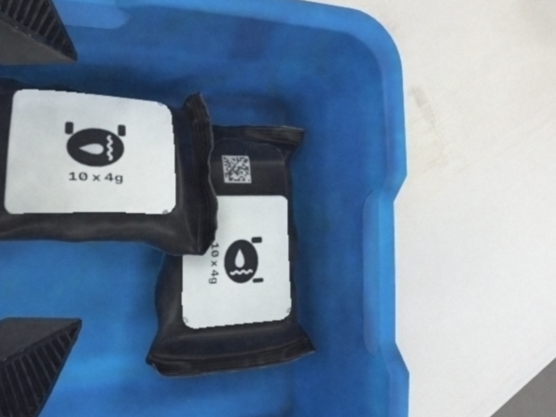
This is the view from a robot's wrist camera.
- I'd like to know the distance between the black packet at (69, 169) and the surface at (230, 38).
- 89 mm
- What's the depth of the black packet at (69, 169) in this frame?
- 211 mm
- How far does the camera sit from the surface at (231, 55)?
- 247 mm
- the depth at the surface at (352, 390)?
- 263 mm
